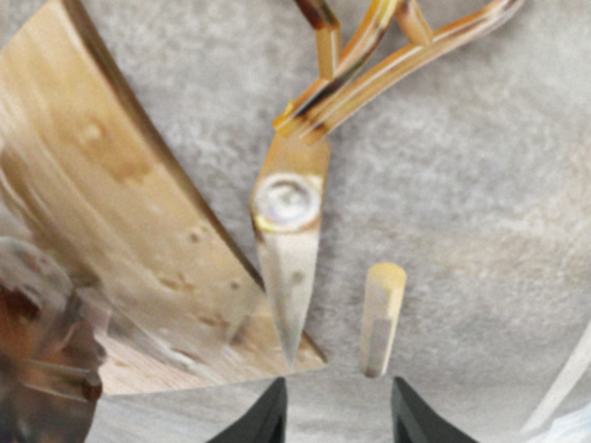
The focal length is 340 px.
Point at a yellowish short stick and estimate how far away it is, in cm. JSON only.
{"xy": [373, 362], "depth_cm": 14.1}
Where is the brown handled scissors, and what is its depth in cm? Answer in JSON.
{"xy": [295, 197], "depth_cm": 9.5}
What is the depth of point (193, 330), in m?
0.141
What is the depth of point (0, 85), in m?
0.066
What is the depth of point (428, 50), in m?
0.070
